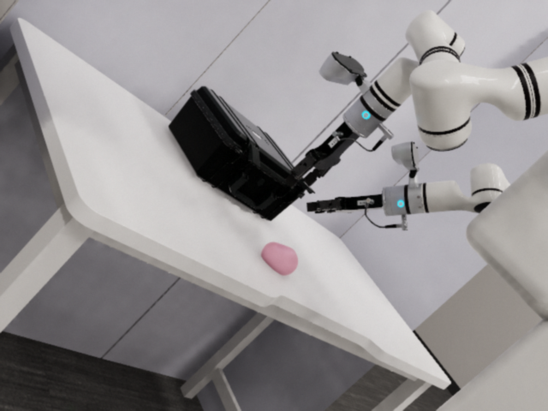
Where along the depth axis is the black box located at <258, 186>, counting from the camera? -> About 1.30 meters.
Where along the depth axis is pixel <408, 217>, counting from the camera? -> About 1.89 meters.
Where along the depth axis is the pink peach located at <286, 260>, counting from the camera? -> About 1.13 meters.
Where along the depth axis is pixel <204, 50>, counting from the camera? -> About 1.38 meters.
